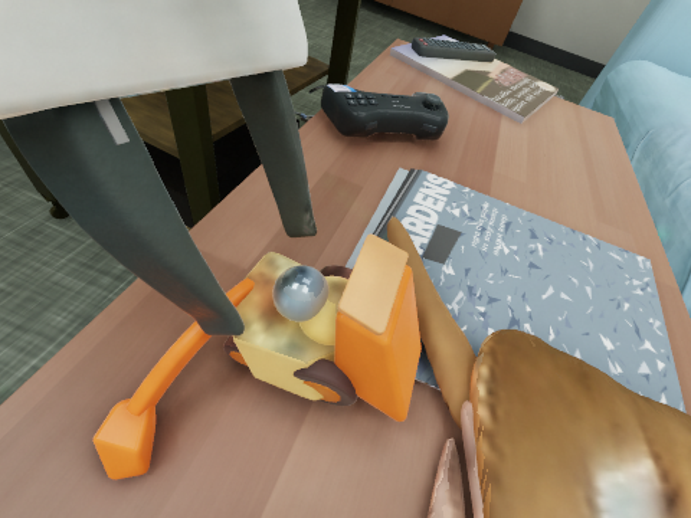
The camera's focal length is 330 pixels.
Prompt: How do the gamepad at pixel (373, 107) and the spot at (670, 383) compare, which is closer to the camera?
Response: The spot at (670, 383).

Prompt: How do the magazine at pixel (530, 94) and the orange toy excavator at pixel (284, 302) compare, which is closer to the camera?
Response: The orange toy excavator.

Prompt: How do the spot at (184, 458) and the spot at (431, 321) compare, which is closer to the camera?
Response: The spot at (184, 458).

Prompt: How do the spot at (125, 315) and the spot at (228, 166) compare, which is closer to the camera?
Response: The spot at (125, 315).

Prompt: How do the spot at (159, 253) and the spot at (20, 428) compare, which is closer to the camera?
Response: The spot at (159, 253).

Prompt: How far would I have to move to get from the magazine at pixel (530, 94) to the orange toy excavator at pixel (284, 302) in a straight line?
Response: About 624 mm.

Prompt: Work out how far the spot at (184, 458) is from the gamepad at pixel (373, 107).
Response: About 356 mm.

